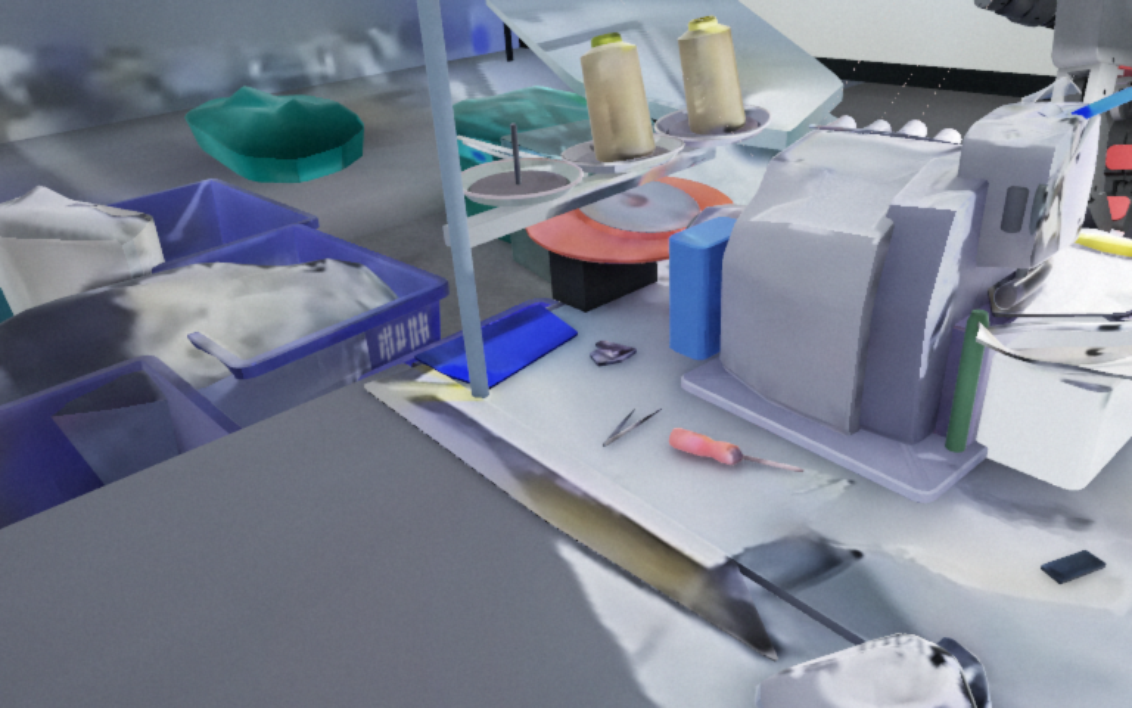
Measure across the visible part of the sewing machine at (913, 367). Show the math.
Real size: about 32.4 cm
Endpoints: (893, 132), (925, 502)
Apparent size = sqrt((925 - 893)^2 + (502 - 132)^2) = 371 px
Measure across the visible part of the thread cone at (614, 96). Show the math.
Real size: about 6.1 cm
Endpoints: (586, 102), (645, 91)
Apparent size = sqrt((645 - 586)^2 + (102 - 91)^2) = 60 px
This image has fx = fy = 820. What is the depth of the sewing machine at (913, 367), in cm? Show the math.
Depth = focal length * real size / apparent size = 820 * 32.4 / 371 = 71.6 cm
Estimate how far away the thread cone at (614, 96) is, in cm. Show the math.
Depth = focal length * real size / apparent size = 820 * 6.1 / 60 = 83.4 cm
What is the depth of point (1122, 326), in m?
0.612
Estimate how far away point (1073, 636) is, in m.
0.517
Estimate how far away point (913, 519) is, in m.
0.622
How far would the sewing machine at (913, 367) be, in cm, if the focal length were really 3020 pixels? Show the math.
Depth = focal length * real size / apparent size = 3020 * 32.4 / 371 = 263.7 cm
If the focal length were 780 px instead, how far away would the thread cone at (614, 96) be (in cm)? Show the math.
Depth = focal length * real size / apparent size = 780 * 6.1 / 60 = 79.3 cm
